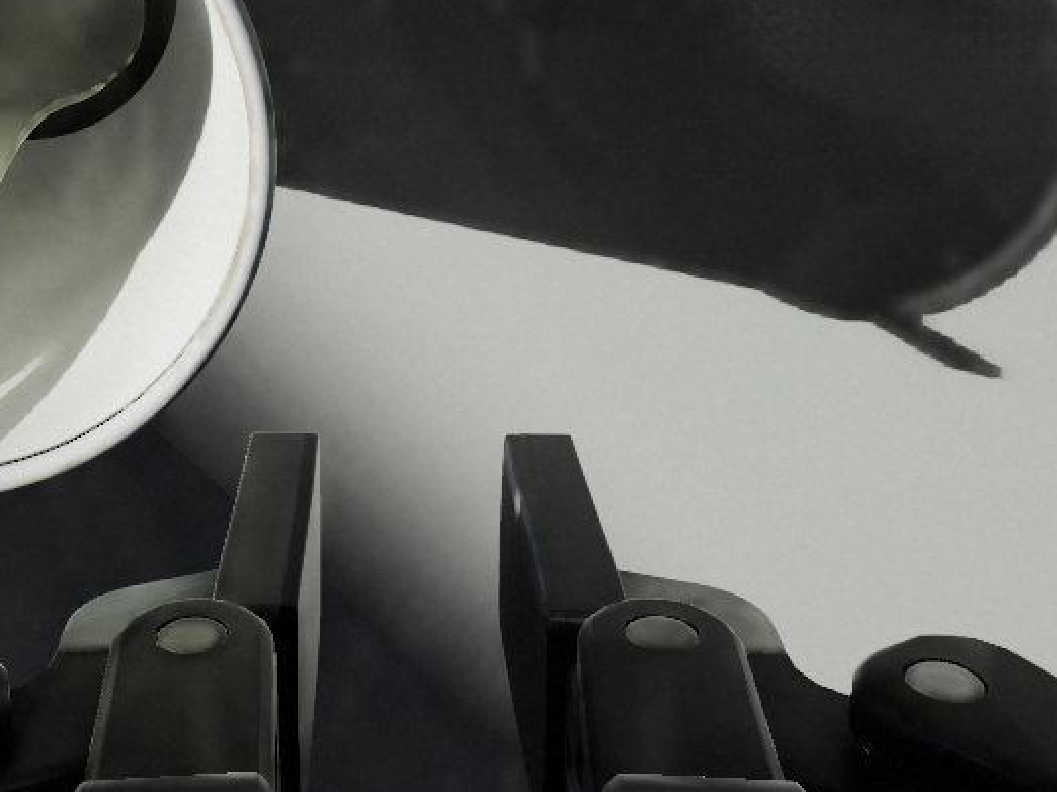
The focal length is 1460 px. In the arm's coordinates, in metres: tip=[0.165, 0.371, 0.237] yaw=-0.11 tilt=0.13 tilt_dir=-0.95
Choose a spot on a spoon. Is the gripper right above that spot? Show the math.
Spoon: at (9, 53)
Where the gripper would land: (327, 131)
Gap right in the image ≈ -0.055 m
Gap up in the image ≈ 0.024 m
Image right, in the arm's axes = (cos(yaw), sin(yaw)) = (cos(-0.11), sin(-0.11)) = (0.994, -0.110)
Image up, in the arm's axes = (-sin(yaw), cos(yaw)) = (0.110, 0.994)
Move = gap right * image right + gap up * image up = -0.055 * (0.994, -0.110) + 0.024 * (0.110, 0.994) = (-0.052, 0.030) m
Goal = tip + move = (0.165, 0.371) + (-0.052, 0.030) = (0.113, 0.401) m
Length of the move = sqrt((-0.052)^2 + 0.030^2) = 0.060 m
Lined up (within 0.02 m)? 0.060 >= 0.02, so no
